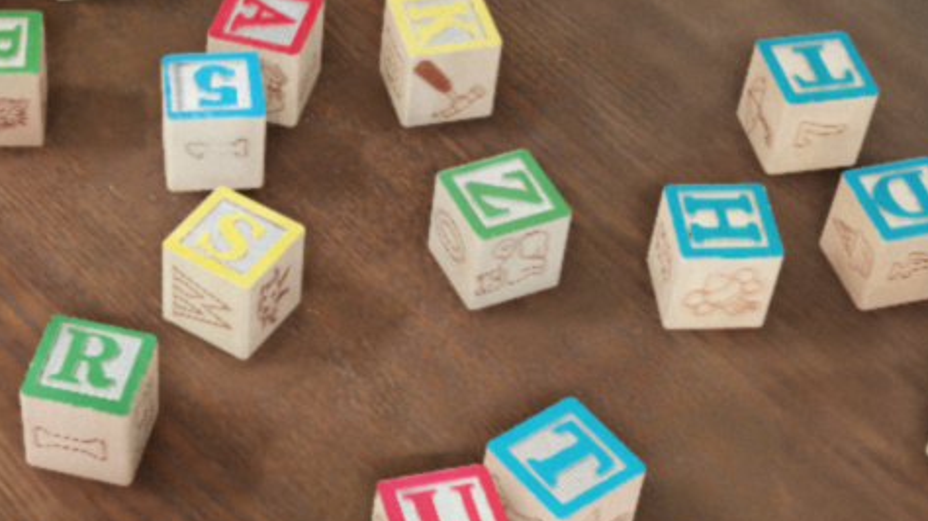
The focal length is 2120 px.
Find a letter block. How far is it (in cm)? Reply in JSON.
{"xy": [905, 220], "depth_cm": 60.2}
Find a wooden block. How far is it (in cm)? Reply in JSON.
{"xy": [235, 259], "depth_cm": 58.9}
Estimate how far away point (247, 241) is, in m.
0.59
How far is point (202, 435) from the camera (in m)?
0.59
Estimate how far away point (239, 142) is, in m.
0.64
